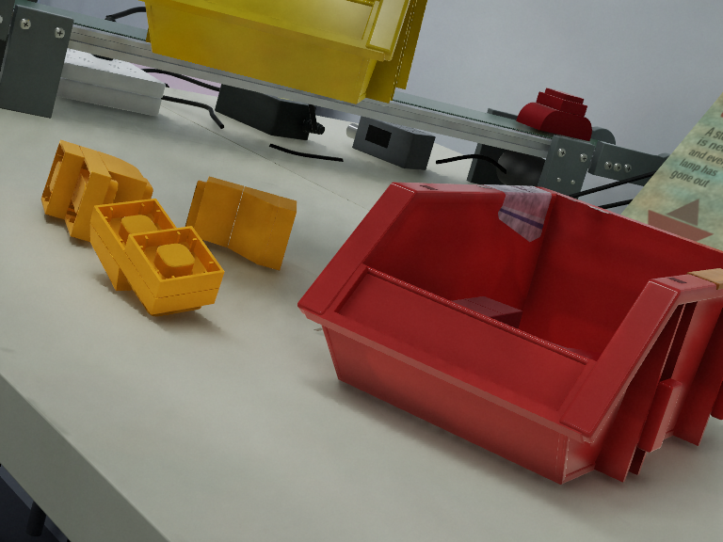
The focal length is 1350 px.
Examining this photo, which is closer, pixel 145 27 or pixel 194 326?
pixel 194 326

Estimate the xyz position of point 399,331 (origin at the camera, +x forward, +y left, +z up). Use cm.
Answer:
(48.0, -1.4, -2.2)

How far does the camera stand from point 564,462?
456mm

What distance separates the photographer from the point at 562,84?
132.5 cm

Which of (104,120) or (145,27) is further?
(145,27)

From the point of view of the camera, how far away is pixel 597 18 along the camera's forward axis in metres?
1.298

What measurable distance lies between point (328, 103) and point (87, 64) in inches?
7.32

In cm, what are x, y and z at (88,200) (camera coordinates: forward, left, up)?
(59.4, 12.1, 3.1)

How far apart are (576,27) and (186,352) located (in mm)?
907

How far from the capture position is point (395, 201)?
20.16 inches

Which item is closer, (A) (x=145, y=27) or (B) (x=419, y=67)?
(B) (x=419, y=67)

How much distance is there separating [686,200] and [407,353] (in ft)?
2.051

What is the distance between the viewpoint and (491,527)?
41.1 cm

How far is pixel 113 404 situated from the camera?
42.3 cm

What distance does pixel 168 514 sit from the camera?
356 mm

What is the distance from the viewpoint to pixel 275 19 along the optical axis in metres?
0.584

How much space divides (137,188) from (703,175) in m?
0.571
